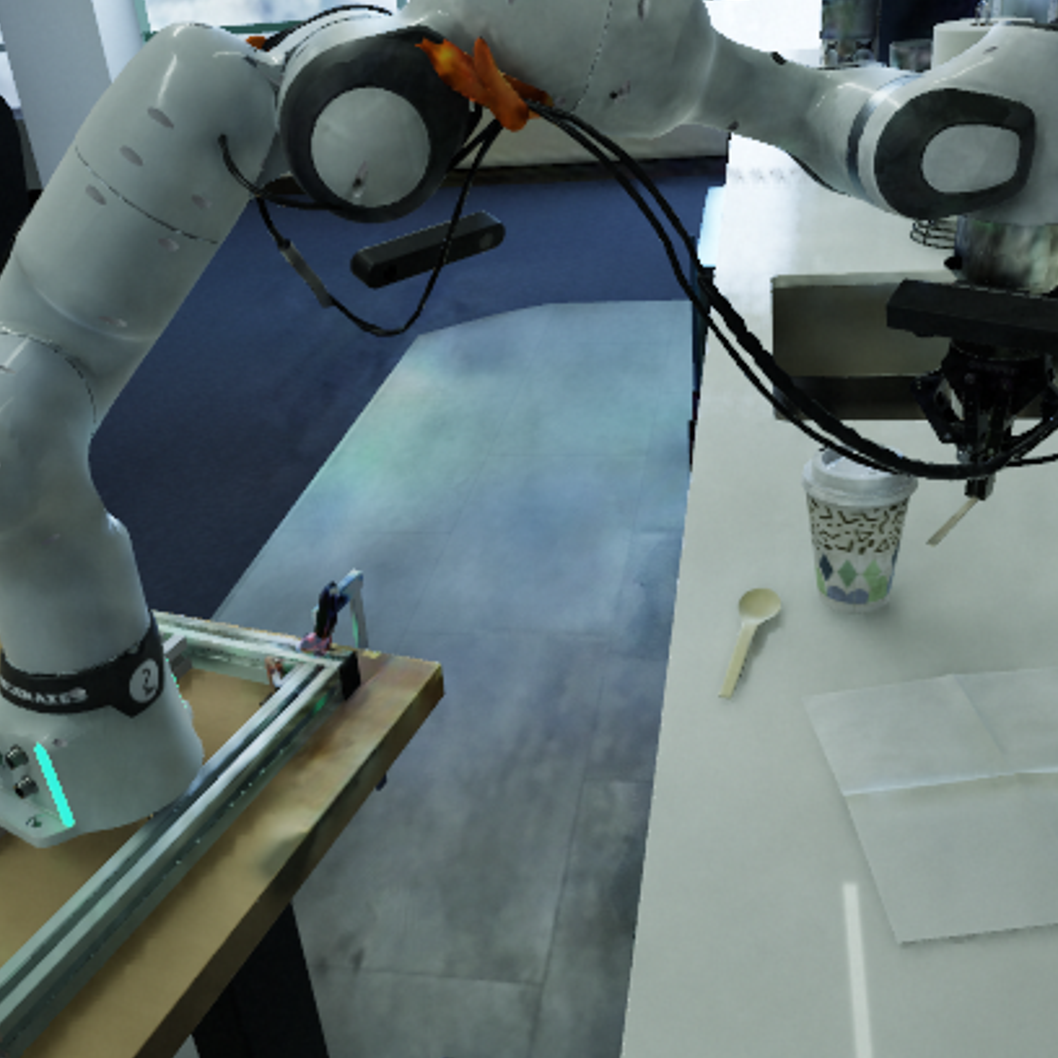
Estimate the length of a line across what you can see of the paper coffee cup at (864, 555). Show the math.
Physical size ≈ 6.5 cm
Edges: (814, 552), (896, 557)
Size in pixels = √((896 - 814)² + (557 - 552)²) = 82 px
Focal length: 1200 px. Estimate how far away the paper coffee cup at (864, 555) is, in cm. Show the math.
Depth = focal length × physical size / size in pixels = 1200 × 6.5 / 82 = 95.1 cm
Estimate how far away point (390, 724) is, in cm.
113.6
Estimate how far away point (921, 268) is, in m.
1.81
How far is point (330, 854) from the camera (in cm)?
203.5
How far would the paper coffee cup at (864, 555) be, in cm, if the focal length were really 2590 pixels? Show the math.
Depth = focal length × physical size / size in pixels = 2590 × 6.5 / 82 = 205.3 cm
